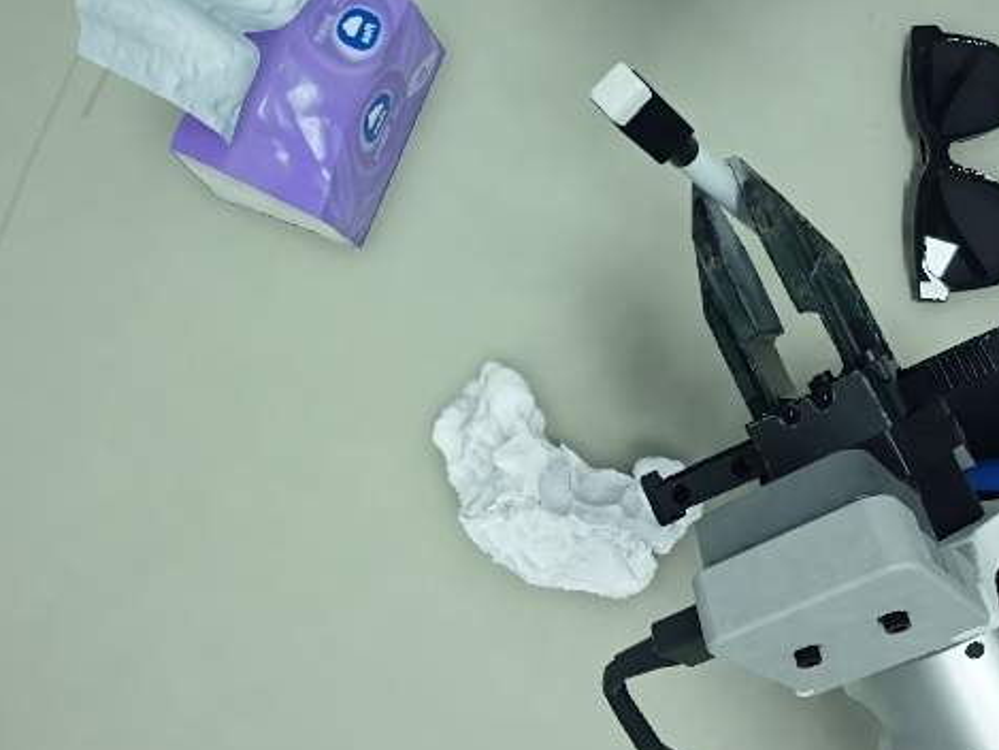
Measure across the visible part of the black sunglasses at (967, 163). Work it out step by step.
Actual size ≈ 13.3 cm
Edge pixels: (965, 36), (971, 291)
Size in the image = √((971 − 965)² + (291 − 36)²) = 255 px
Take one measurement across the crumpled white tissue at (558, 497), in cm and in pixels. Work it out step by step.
Actual size ≈ 12.5 cm
Edge pixels: (434, 429), (660, 553)
Size in the image = √((660 − 434)² + (553 − 429)²) = 258 px
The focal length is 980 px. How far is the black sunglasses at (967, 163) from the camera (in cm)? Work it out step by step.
Depth = focal length × actual size / size in the image = 980 × 13.3 / 255 = 51.1 cm
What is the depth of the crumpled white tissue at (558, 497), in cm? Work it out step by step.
Depth = focal length × actual size / size in the image = 980 × 12.5 / 258 = 47.5 cm
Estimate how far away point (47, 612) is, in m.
0.493
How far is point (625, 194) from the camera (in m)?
0.507
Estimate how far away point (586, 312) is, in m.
0.497
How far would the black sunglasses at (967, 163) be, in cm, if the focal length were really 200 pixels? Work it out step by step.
Depth = focal length × actual size / size in the image = 200 × 13.3 / 255 = 10.4 cm
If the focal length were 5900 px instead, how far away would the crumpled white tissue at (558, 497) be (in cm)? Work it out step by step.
Depth = focal length × actual size / size in the image = 5900 × 12.5 / 258 = 285.9 cm
